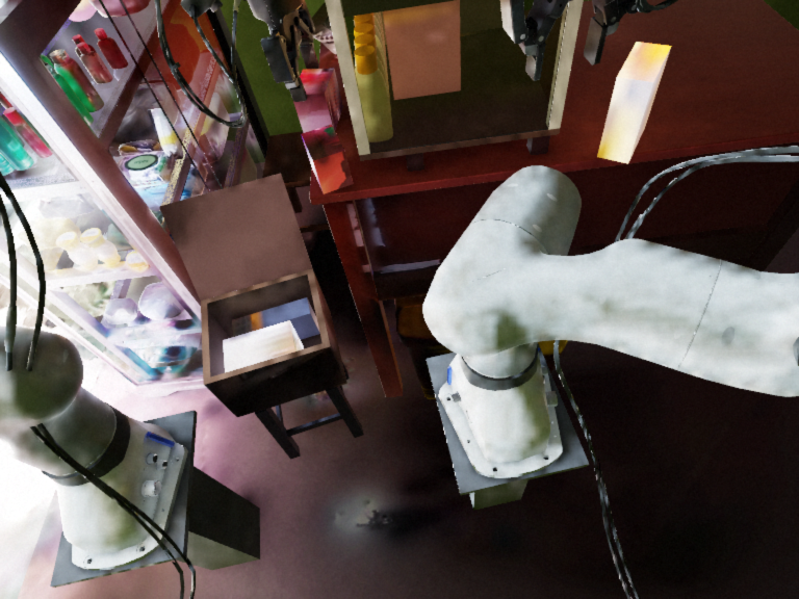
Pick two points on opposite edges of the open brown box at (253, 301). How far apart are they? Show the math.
True size: about 44.4 cm
Edges: (223, 189), (282, 403)
Size in pixels = sqrt((282 - 223)^2 + (403 - 189)^2) = 222 px
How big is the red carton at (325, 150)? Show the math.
True size: about 9.2 cm
Edges: (318, 128), (338, 189)
Size in pixels = sqrt((338 - 318)^2 + (189 - 128)^2) = 64 px
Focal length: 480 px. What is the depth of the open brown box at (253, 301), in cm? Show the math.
Depth = focal length * true size / size in pixels = 480 * 44.4 / 222 = 96.0 cm
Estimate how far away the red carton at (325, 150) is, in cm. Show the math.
Depth = focal length * true size / size in pixels = 480 * 9.2 / 64 = 69.0 cm
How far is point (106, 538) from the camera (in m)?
0.679
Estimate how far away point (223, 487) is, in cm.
99.1
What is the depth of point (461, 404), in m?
0.770
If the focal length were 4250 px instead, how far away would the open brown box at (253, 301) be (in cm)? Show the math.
Depth = focal length * true size / size in pixels = 4250 * 44.4 / 222 = 850.0 cm
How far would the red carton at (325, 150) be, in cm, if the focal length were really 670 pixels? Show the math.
Depth = focal length * true size / size in pixels = 670 * 9.2 / 64 = 96.3 cm
